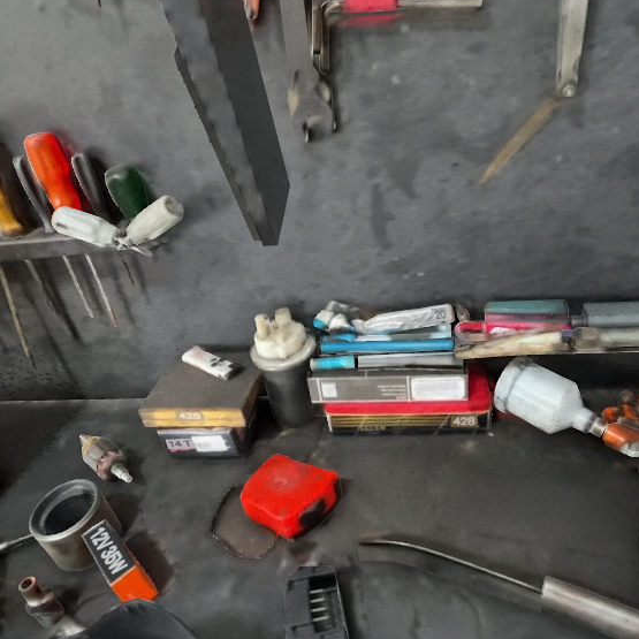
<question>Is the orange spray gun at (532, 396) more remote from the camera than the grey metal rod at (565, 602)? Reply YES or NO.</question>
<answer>YES</answer>
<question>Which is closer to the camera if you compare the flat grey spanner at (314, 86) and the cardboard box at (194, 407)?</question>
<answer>the flat grey spanner</answer>
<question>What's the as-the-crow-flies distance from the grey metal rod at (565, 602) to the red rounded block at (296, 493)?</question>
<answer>around 22.2 cm</answer>
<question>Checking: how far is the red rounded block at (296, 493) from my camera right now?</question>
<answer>around 47.6 cm</answer>
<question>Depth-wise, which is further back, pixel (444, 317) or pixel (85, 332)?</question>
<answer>pixel (85, 332)</answer>
